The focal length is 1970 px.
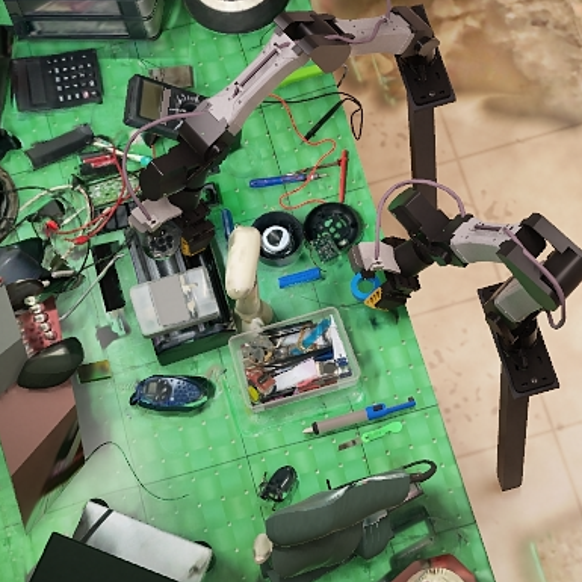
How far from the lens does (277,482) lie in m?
3.31

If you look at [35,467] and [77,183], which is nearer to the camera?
[35,467]

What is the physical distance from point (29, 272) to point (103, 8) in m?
0.55

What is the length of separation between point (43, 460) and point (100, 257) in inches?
16.01

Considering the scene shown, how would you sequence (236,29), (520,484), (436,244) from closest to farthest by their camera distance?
(436,244)
(236,29)
(520,484)

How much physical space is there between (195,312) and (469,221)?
0.51 m

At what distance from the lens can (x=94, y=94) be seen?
3637mm

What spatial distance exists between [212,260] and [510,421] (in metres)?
0.68

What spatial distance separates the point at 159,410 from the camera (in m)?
3.38

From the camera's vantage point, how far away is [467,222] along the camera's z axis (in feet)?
10.43

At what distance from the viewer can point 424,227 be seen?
3.24 m

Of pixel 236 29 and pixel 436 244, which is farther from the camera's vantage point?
pixel 236 29

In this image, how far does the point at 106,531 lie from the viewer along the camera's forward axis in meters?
3.28

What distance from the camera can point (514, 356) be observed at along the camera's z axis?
11.015 ft

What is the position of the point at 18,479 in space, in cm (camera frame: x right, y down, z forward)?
(-44.7, 31.1, 323.3)

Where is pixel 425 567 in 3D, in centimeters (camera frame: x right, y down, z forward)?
(21.8, 44.9, 321.3)

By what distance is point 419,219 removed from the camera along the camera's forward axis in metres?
3.24

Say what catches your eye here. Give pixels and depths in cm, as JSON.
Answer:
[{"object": "clear plastic parts box", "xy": [343, 383], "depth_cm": 334.0}]
